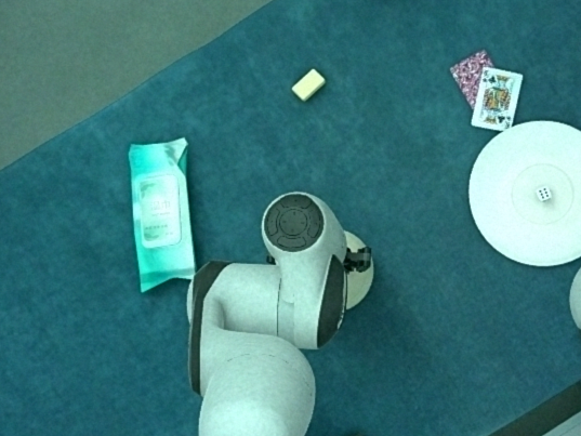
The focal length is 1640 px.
- the face-down playing card at column 470, row 84-to-pixel column 86, row 22 depth gap: 0.86 metres
- distance from the face-down playing card at column 470, row 84 to the white plate at column 549, row 224: 0.23 metres
- camera-to-white plate at column 549, row 224 distance: 2.25 metres
- distance between pixel column 45, row 342 and pixel column 580, row 73: 0.85 metres
- measured depth of pixel column 45, row 342: 2.33 metres
